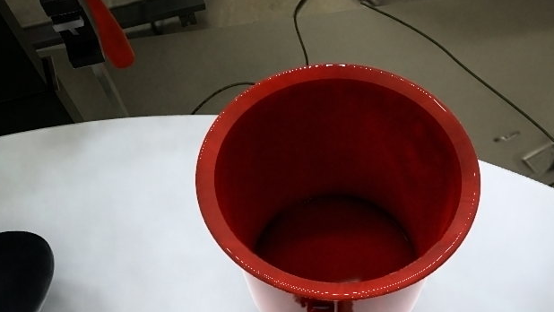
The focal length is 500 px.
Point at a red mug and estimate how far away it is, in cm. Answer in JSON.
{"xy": [377, 169], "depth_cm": 22.3}
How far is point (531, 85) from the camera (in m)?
1.335
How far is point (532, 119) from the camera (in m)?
1.269
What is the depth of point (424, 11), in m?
1.466
